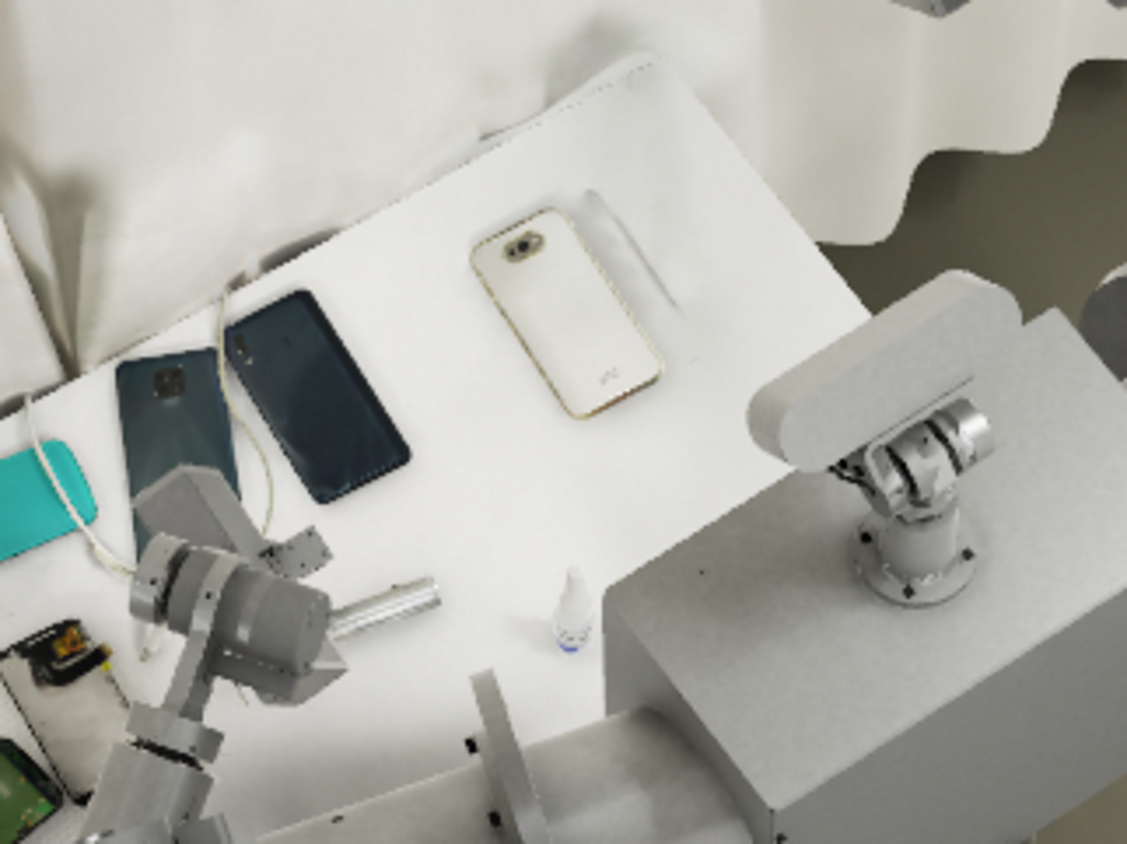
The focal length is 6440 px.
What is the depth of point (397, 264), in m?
4.63
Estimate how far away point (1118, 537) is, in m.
3.69
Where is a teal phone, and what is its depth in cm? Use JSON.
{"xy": [19, 488], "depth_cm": 452.8}
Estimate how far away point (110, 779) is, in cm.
407.3
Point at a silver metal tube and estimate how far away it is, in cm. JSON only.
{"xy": [407, 600], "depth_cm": 449.0}
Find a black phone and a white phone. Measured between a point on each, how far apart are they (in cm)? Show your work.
Black phone: at (302, 383), depth ≈ 457.4 cm
White phone: at (558, 323), depth ≈ 460.2 cm
Difference in the image plane ≈ 18.5 cm
Depth difference = 460.2 − 457.4 = 2.8 cm
Straight-line distance = √(difference in the image plane² + depth difference²) = √(18.5² + 2.8²) = 18.7 cm
